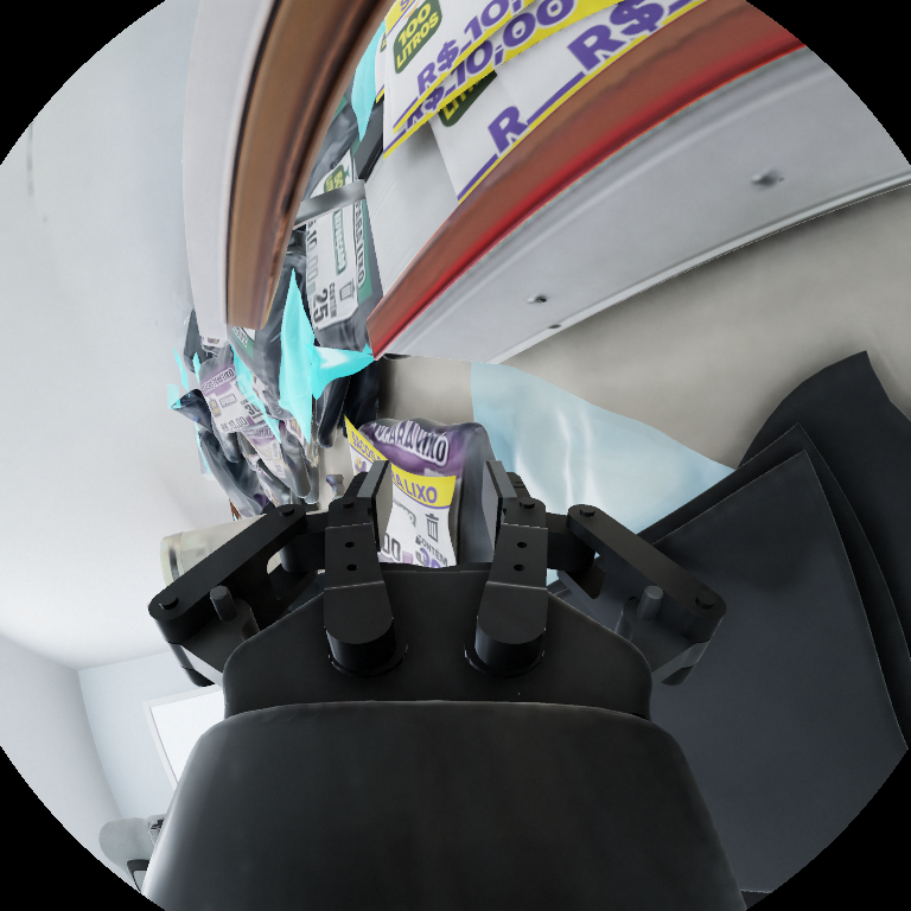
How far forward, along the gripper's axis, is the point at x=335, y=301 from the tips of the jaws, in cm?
About 13.7 cm

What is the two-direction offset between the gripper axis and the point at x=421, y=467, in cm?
Left 1.0 cm / down 1.4 cm

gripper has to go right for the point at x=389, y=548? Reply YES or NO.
NO

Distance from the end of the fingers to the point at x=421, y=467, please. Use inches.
About 2.3 in

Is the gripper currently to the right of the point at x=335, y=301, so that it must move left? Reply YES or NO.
YES

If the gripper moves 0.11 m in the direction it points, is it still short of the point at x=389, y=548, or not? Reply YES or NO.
NO

